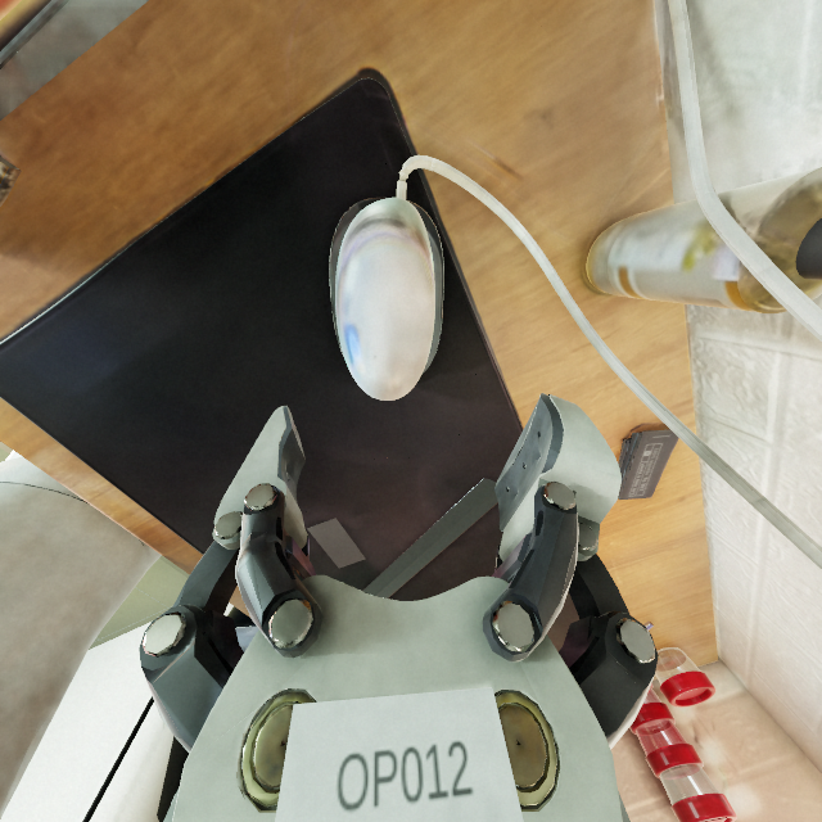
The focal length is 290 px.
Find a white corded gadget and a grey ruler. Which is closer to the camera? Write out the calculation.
White corded gadget: at (376, 287), depth: about 12.4 cm
Grey ruler: at (443, 532), depth: about 35.0 cm
Comparison: 12.4 < 35.0
Closer: white corded gadget
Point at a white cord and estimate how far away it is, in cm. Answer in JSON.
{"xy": [791, 531], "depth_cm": 11.1}
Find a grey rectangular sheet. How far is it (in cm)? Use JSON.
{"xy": [342, 556], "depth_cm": 36.0}
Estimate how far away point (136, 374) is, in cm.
25.0
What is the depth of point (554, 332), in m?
0.258
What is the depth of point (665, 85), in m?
0.195
